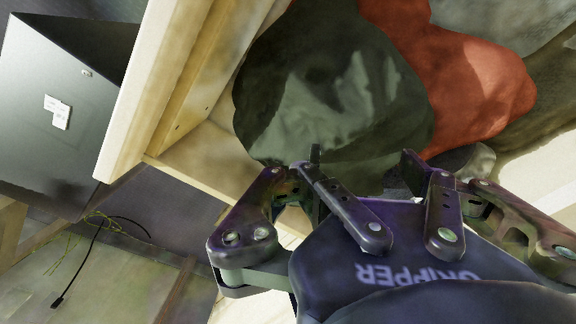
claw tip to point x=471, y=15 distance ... 249mm
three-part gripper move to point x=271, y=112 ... 85mm to the left / 21mm up / 52mm forward
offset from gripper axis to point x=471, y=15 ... 155mm to the right / 122mm up
